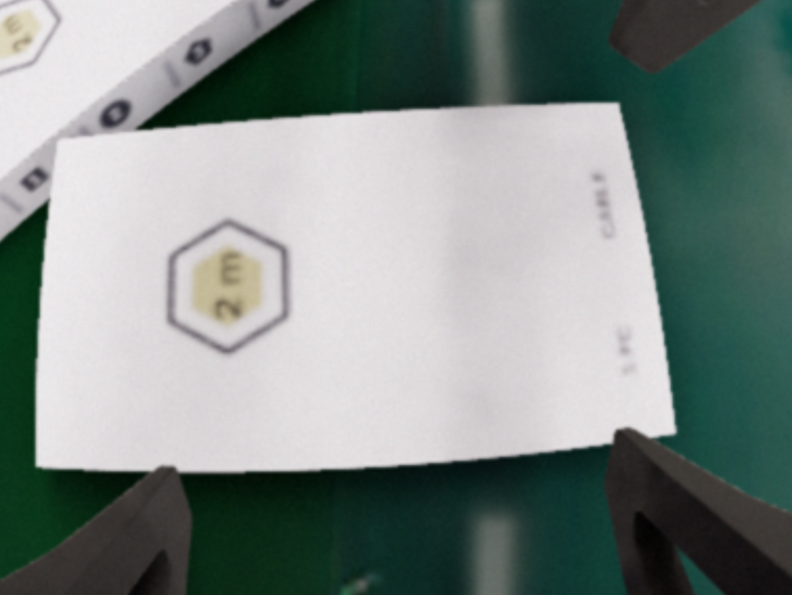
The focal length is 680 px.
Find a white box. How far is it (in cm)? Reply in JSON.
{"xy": [327, 275], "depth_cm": 19.6}
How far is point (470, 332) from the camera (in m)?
0.190
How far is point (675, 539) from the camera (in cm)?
8.1
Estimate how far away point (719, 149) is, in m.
0.242
